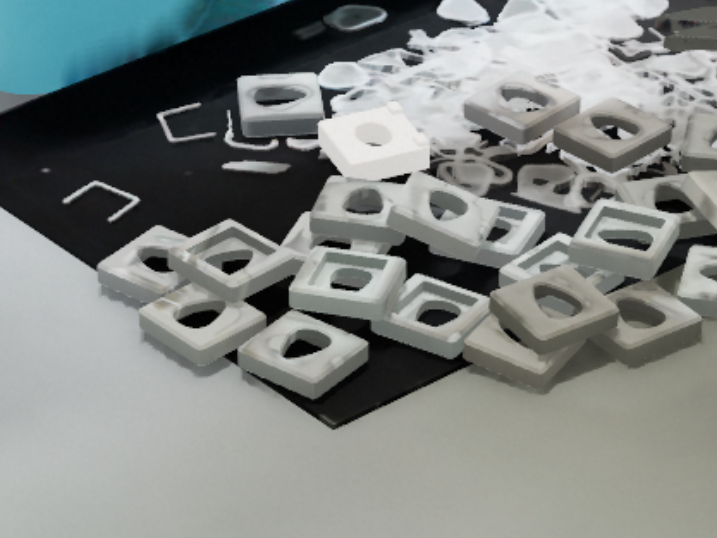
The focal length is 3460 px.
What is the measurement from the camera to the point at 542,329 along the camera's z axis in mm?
1023

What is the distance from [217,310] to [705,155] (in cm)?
17.2

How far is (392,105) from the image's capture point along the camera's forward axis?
113.4 centimetres

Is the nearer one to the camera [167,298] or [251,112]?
[167,298]

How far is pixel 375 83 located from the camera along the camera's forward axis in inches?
45.99

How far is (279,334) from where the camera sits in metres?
1.03

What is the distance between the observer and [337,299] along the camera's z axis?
1.04 m

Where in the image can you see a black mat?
(179,184)

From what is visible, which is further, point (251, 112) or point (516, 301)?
point (251, 112)

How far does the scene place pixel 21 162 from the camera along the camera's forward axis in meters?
1.13

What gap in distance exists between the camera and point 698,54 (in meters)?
1.19

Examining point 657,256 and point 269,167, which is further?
point 269,167

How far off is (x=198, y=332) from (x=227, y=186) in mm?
97

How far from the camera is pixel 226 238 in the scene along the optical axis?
106.9cm

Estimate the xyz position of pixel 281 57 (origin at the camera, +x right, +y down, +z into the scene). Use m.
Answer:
(-0.027, -0.073, 1.189)

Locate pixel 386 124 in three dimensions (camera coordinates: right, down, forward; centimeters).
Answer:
(0.9, -4.7, 112.8)

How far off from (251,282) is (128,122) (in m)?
0.13

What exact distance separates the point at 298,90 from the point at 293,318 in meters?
0.14
